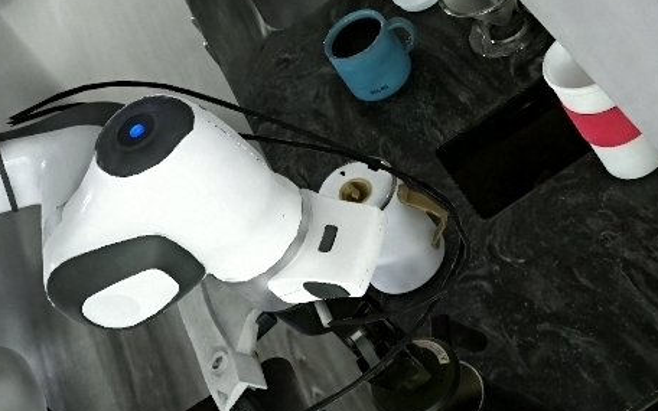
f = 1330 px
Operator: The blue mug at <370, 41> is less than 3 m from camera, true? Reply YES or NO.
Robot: YES
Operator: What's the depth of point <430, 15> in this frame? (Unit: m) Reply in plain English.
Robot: The photo places point <430, 15> at a depth of 1.697 m.
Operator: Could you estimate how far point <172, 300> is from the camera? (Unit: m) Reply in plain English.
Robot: The range from the camera to point <172, 300> is 0.911 m.
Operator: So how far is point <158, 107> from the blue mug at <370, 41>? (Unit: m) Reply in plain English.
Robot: The distance from point <158, 107> to the blue mug at <370, 41> is 0.817 m.
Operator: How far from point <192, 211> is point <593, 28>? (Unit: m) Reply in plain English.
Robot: The straight-line distance between point <593, 28> and point <192, 211> is 0.290 m.
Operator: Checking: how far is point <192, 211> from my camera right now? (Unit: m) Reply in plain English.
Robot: Point <192, 211> is at a depth of 0.870 m.
